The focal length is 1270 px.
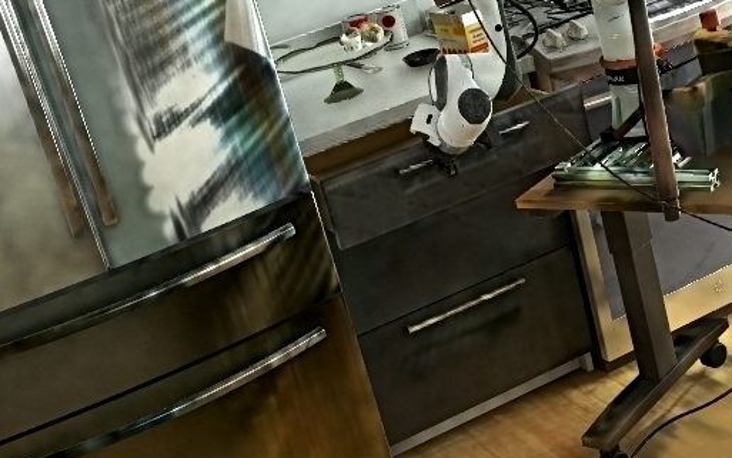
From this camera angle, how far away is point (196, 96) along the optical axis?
2.535 meters

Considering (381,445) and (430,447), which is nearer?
(381,445)

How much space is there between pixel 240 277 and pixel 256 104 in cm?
36.1

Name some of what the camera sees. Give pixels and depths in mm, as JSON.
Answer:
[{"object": "counter drawer", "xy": [457, 357], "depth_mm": 3211}]

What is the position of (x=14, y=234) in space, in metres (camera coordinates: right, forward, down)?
(-0.667, 2.451, 0.010)

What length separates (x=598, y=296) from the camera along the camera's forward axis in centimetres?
327.9

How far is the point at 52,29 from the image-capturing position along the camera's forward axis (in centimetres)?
233.4

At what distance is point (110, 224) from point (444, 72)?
720 millimetres

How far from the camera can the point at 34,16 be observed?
2318 millimetres

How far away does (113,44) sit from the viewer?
2440 mm

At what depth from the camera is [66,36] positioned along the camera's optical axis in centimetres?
240.0

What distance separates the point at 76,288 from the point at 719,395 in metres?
1.588

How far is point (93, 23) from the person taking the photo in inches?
95.10

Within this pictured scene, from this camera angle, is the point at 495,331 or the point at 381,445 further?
the point at 495,331

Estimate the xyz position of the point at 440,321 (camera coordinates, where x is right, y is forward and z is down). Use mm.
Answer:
(186, 3167, 232)

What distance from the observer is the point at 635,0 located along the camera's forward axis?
7.381ft

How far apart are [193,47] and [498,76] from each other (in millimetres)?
608

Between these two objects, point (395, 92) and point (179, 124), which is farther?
point (395, 92)
